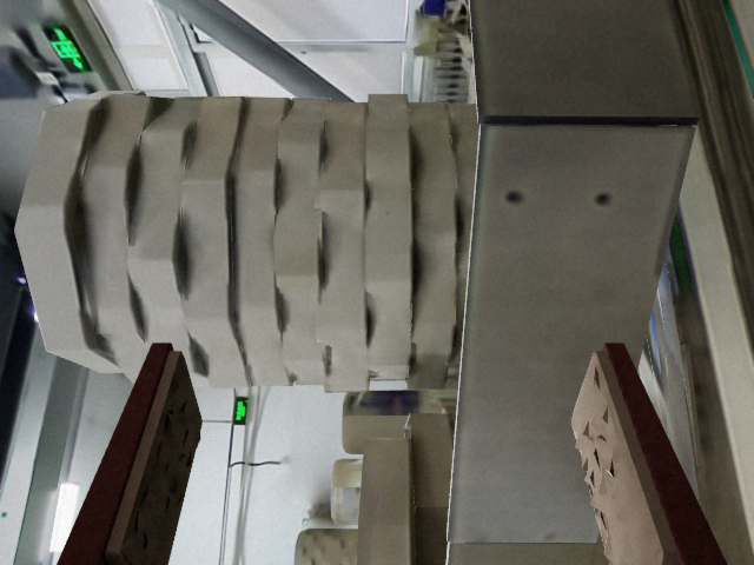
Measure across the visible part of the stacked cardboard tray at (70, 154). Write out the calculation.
True size ≈ 29.1 cm
Edges: (63, 357), (85, 95)
Size in pixels = √((85 - 63)² + (357 - 95)²) = 263 px
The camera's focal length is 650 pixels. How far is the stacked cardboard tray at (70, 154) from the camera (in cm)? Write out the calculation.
Depth = focal length × true size / size in pixels = 650 × 29.1 / 263 = 71.9 cm
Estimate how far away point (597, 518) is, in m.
0.12
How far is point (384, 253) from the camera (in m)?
0.69
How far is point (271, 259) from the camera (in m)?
0.70
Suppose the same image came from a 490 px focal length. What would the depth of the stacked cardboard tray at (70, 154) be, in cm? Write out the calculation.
Depth = focal length × true size / size in pixels = 490 × 29.1 / 263 = 54.2 cm
